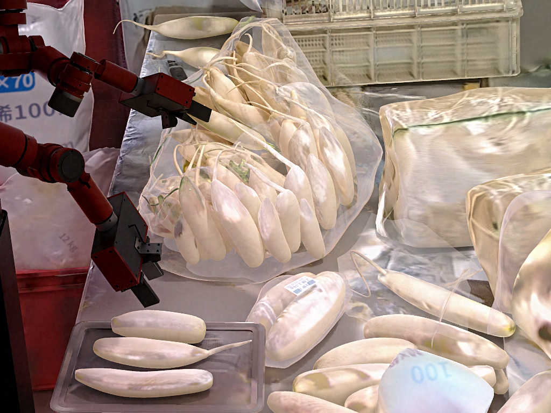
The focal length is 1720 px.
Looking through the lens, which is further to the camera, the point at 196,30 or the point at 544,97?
the point at 196,30

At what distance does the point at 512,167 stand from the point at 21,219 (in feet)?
4.76

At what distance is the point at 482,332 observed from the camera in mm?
3076

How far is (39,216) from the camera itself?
4.22 meters

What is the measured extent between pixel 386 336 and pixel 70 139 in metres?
1.67

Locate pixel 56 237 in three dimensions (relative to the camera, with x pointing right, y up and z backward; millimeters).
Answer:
(-531, -76, -4170)

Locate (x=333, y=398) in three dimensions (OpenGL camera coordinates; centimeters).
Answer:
(9.7, -32.4, -289.8)

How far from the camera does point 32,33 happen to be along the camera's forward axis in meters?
4.31

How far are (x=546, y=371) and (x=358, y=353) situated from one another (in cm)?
32.3

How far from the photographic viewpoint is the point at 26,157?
106.42 inches

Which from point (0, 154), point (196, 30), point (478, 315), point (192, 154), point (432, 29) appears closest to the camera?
point (0, 154)

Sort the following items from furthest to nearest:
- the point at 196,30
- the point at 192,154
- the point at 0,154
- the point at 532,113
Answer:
the point at 196,30 → the point at 192,154 → the point at 532,113 → the point at 0,154

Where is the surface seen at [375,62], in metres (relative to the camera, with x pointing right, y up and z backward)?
(0.225, 0.323, -3.868)

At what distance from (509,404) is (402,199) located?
597mm

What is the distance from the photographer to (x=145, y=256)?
113.80 inches

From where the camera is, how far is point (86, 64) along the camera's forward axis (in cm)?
334.2

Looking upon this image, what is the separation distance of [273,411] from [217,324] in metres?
0.19

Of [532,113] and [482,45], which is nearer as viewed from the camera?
[532,113]

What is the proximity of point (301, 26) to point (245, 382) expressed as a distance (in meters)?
1.20

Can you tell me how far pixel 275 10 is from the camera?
3823 millimetres

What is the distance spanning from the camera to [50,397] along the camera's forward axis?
428.0 cm

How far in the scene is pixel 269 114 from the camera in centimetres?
357.2
